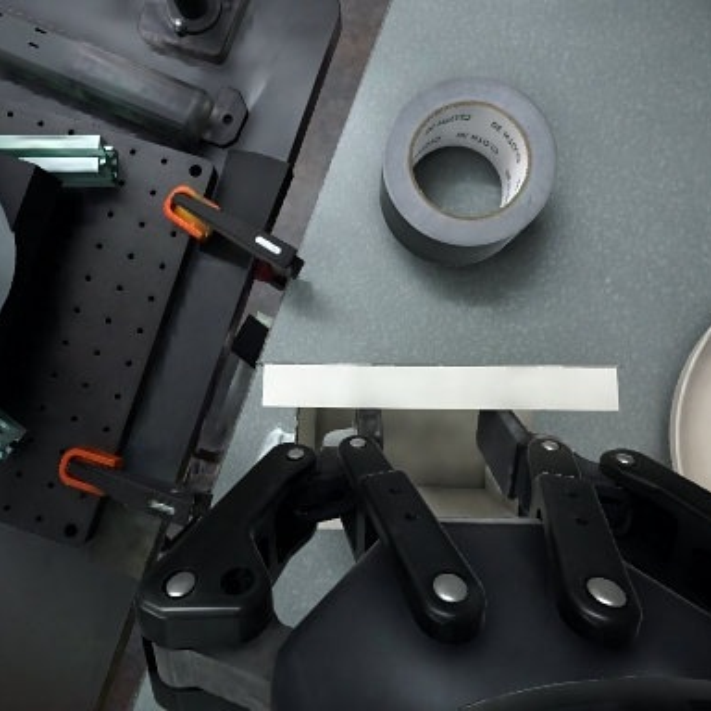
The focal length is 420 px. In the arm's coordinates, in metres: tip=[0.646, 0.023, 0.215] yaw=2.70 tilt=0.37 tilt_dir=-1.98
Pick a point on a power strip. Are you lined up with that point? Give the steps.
Power strip: pixel (180, 112)
Where the gripper would land: (398, 397)
Gap right in the image ≈ -0.165 m
Gap up in the image ≈ 0.209 m
Image right, in the arm's axes = (cos(yaw), sin(yaw)) = (cos(2.70), sin(2.70)) = (-0.904, 0.427)
Image up, in the arm's axes = (-sin(yaw), cos(yaw)) = (-0.427, -0.904)
Move = gap right · image right + gap up · image up = -0.165 · (-0.904, 0.427) + 0.209 · (-0.427, -0.904) = (0.060, -0.259) m
Target = tip + move = (0.646, 0.023) + (0.060, -0.259) = (0.706, -0.236) m
Distance to move = √(0.060² + (-0.259)²) = 0.266 m
Lined up (within 0.02 m)? 0.266 ≥ 0.02, so no
